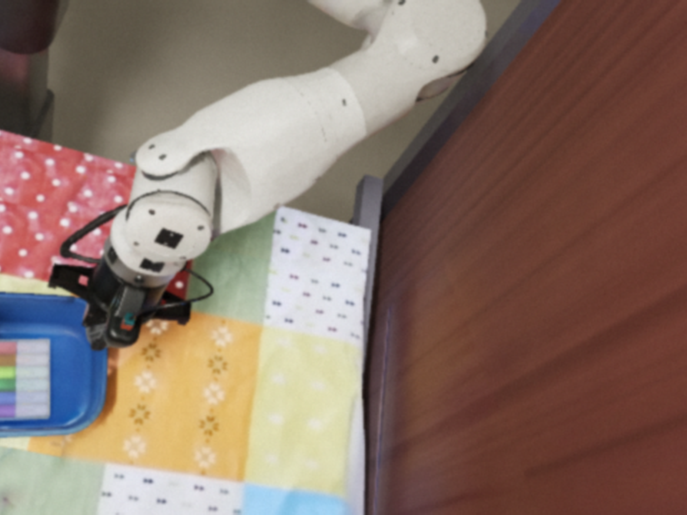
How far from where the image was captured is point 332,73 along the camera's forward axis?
794 mm

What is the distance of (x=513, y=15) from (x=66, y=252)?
0.611 m

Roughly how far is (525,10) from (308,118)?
0.393m

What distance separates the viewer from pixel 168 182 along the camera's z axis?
718 mm

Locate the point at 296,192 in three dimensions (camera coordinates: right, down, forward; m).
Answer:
(-0.045, -0.063, 0.800)

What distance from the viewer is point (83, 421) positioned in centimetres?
94.9

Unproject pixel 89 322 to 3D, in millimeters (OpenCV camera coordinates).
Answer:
(-266, 68, 866)

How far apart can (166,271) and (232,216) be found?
0.081 metres

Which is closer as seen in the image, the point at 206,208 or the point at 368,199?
the point at 206,208

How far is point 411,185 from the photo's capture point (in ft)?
4.442

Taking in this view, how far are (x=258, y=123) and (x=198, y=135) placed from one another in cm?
5.4

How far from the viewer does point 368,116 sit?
79.8 centimetres

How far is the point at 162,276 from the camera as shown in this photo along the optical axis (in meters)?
0.796

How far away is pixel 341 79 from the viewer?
0.789m

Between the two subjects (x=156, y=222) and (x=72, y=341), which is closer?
(x=156, y=222)

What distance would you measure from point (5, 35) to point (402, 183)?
2.080ft

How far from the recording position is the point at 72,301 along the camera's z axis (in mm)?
990

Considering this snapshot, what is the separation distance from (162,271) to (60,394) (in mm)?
316

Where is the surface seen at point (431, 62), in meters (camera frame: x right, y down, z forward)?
(0.085, -0.188, 0.807)

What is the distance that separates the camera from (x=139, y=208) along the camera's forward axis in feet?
2.316

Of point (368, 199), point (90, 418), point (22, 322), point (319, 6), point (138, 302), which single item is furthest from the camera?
point (368, 199)

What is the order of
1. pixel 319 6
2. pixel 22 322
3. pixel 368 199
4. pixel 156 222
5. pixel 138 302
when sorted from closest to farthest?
pixel 156 222 < pixel 138 302 < pixel 319 6 < pixel 22 322 < pixel 368 199

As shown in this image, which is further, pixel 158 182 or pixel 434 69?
pixel 434 69
